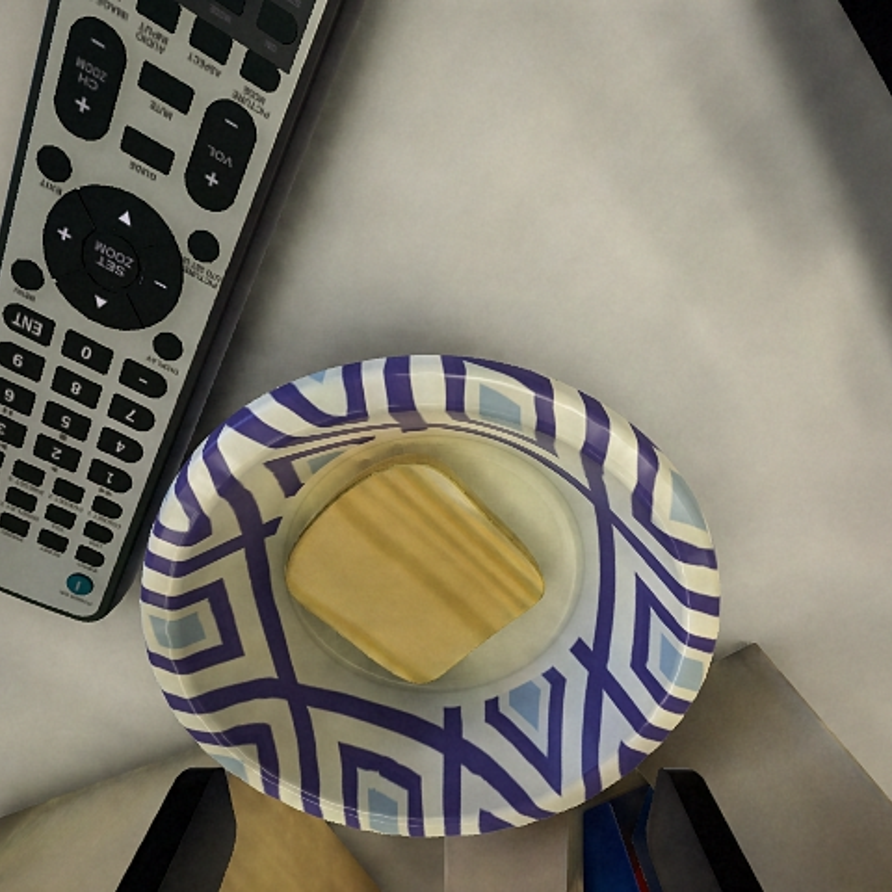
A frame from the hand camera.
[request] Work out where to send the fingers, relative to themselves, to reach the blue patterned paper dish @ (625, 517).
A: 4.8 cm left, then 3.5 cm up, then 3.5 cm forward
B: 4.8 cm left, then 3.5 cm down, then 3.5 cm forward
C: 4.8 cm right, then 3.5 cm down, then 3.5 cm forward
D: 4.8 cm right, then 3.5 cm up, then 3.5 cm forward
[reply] D
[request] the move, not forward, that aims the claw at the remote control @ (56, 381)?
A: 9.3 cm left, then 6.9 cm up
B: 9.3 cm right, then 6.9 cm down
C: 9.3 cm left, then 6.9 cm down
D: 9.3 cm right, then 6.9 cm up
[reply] A
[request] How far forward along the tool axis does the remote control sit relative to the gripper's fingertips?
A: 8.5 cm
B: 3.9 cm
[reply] B
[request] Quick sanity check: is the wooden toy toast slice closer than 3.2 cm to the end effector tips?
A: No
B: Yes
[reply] A
